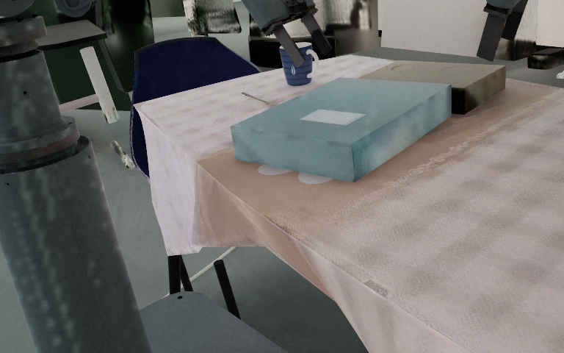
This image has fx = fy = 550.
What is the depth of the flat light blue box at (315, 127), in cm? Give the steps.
Actual size: about 30.7 cm
Edge pixels: (237, 123), (425, 134)
Size in the image = sqrt((425 - 237)^2 + (134 - 123)^2) = 188 px
Distance from the camera = focal length * actual size / size in the image = 550 * 30.7 / 188 = 89.8 cm
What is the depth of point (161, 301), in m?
1.297
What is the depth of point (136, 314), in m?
0.912
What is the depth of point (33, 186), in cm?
73.4
